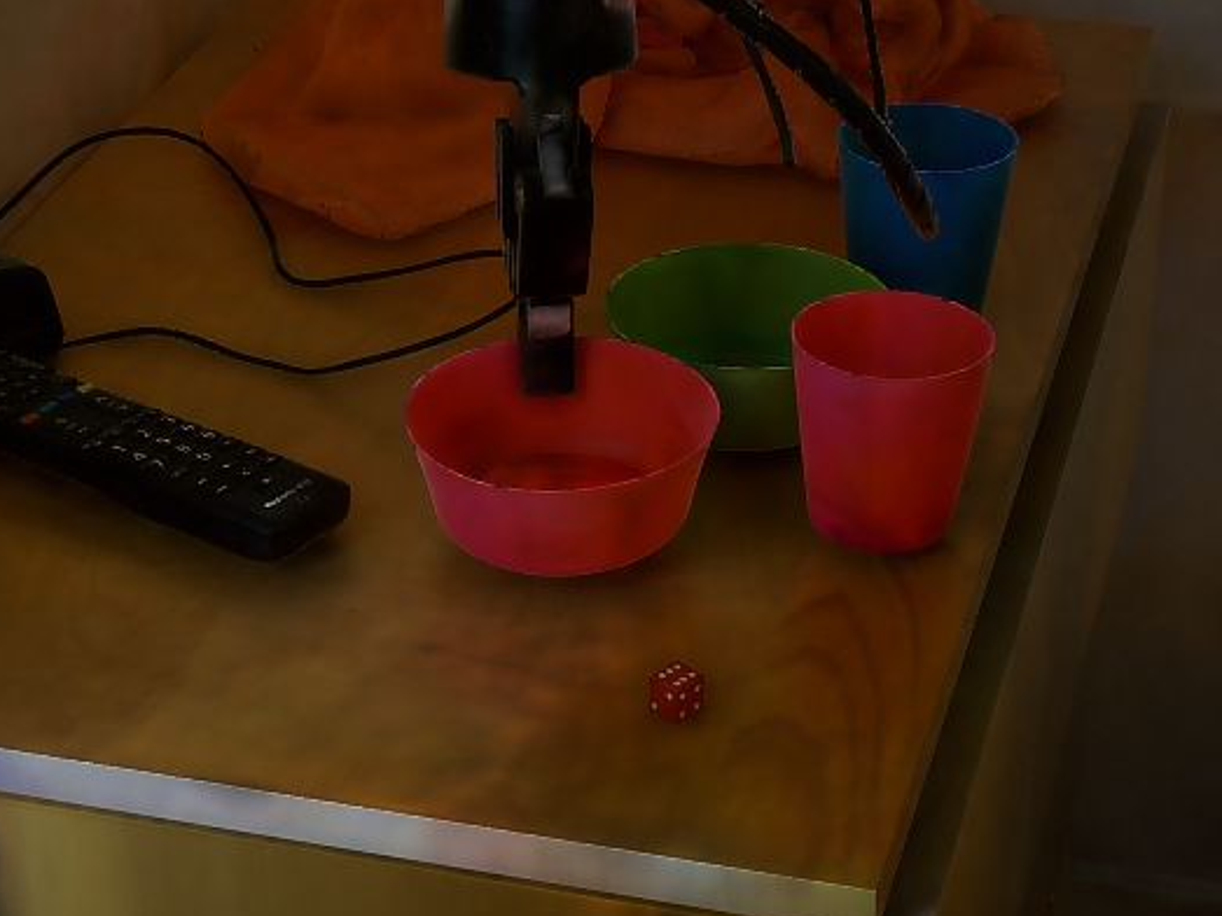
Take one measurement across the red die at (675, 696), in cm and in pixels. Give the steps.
Actual size: about 2.3 cm
Edges: (673, 724), (678, 661)
Size in pixels = sqrt((678 - 673)^2 + (724 - 661)^2) = 63 px
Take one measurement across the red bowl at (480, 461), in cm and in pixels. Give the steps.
Actual size: about 10.8 cm
Edges: (420, 466), (710, 445)
Size in pixels = sqrt((710 - 420)^2 + (466 - 445)^2) = 291 px
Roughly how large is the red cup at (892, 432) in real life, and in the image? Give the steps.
Actual size: about 10.3 cm
Edges: (892, 289), (892, 553)
Size in pixels = 553 - 289 = 264 px
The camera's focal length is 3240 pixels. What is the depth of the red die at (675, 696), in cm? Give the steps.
Depth = focal length * actual size / size in pixels = 3240 * 2.3 / 63 = 118.3 cm
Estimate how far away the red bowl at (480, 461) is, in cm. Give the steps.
Depth = focal length * actual size / size in pixels = 3240 * 10.8 / 291 = 120.2 cm
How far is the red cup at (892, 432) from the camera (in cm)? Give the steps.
Depth = focal length * actual size / size in pixels = 3240 * 10.3 / 264 = 126.4 cm
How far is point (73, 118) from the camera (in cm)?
163.0
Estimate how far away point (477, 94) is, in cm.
154.7
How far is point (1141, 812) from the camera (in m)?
2.026
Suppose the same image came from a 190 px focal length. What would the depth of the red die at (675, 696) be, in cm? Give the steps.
Depth = focal length * actual size / size in pixels = 190 * 2.3 / 63 = 6.9 cm
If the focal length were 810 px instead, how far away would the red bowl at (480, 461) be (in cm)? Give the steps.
Depth = focal length * actual size / size in pixels = 810 * 10.8 / 291 = 30.1 cm
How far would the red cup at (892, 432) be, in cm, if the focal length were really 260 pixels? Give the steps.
Depth = focal length * actual size / size in pixels = 260 * 10.3 / 264 = 10.1 cm
